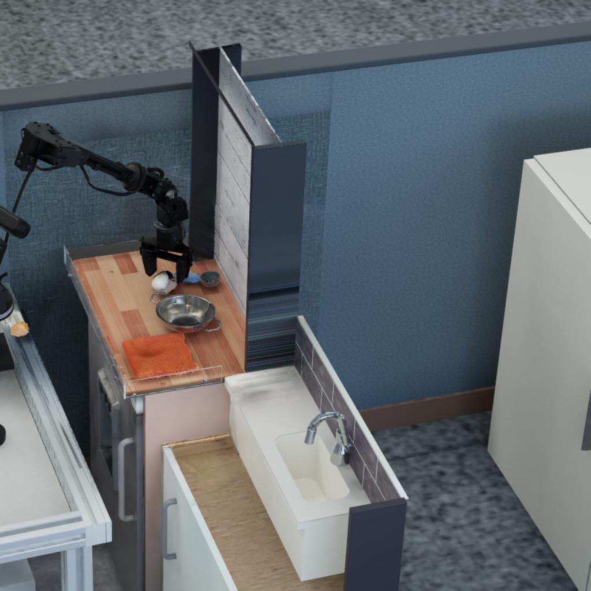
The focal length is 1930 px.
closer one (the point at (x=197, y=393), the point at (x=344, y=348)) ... The point at (x=197, y=393).
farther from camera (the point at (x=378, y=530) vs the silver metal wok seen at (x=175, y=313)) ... The silver metal wok seen at (x=175, y=313).
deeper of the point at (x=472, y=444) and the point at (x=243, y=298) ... The point at (x=472, y=444).
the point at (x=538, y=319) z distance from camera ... 352 centimetres.
